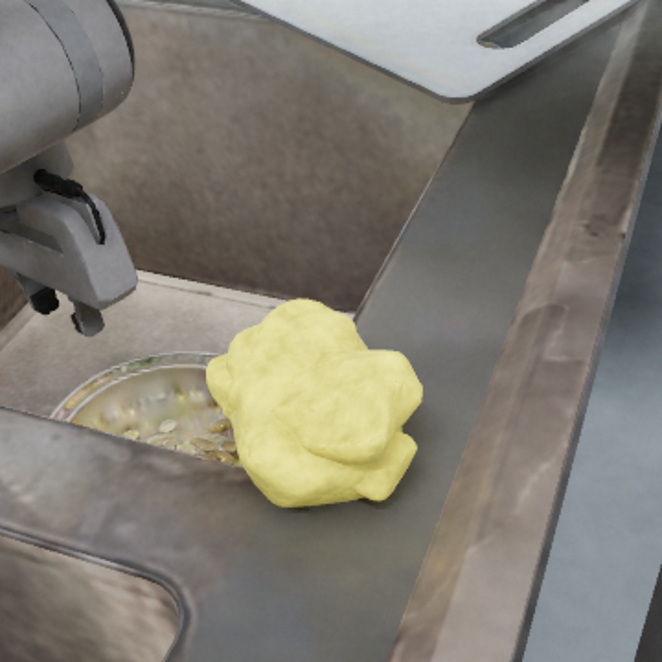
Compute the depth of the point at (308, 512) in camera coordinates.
0.425 m
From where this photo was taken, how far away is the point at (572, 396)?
0.451 m
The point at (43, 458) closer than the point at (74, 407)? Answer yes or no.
yes
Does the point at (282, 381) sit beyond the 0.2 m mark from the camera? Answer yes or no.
yes
